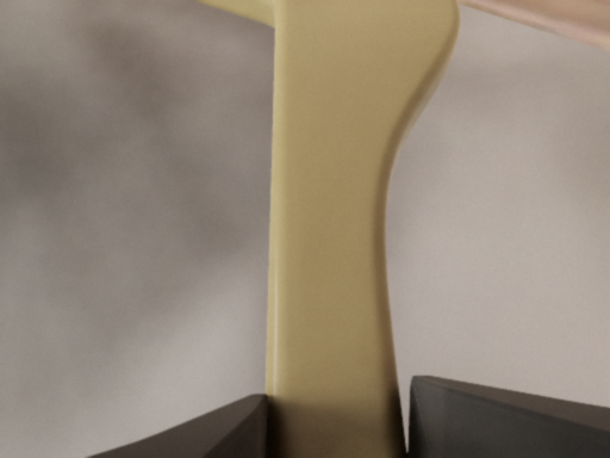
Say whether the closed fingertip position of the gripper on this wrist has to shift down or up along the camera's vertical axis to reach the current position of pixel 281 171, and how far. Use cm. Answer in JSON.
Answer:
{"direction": "up", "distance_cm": 4.0}

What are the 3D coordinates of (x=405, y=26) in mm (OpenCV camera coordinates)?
(25, -49, 116)

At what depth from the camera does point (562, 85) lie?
20.3 cm

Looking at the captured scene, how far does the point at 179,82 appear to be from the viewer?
20.6cm

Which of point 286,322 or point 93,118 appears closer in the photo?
point 286,322

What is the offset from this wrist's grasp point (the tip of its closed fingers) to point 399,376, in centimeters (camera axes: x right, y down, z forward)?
(2.1, 1.1, 6.1)

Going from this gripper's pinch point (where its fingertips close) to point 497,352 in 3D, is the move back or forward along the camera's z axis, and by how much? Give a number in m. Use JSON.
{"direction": "forward", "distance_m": 0.065}

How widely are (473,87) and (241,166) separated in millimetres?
106

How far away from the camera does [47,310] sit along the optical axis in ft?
0.467

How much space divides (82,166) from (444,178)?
0.439ft

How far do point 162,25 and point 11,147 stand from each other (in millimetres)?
94

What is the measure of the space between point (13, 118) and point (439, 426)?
20.4 centimetres

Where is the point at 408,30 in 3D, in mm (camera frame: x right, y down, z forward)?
(25, -48, 115)

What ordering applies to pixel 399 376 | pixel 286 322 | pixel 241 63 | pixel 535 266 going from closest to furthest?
pixel 286 322 < pixel 399 376 < pixel 535 266 < pixel 241 63

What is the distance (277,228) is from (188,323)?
7.1cm

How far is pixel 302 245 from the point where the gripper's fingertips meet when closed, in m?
0.029

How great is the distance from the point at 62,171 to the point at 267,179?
76mm

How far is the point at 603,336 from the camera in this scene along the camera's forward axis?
136 mm

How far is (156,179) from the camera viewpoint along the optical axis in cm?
17.3

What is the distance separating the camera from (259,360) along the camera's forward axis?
133 mm

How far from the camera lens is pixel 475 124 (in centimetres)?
18.9

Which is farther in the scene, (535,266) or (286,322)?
(535,266)

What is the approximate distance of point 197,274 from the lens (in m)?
0.149

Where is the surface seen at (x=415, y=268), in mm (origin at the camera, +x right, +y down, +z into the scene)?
(35, 13, 150)

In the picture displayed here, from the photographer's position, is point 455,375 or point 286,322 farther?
point 455,375

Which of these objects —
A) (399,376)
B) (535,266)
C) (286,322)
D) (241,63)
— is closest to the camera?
(286,322)

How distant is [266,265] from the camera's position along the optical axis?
0.496ft
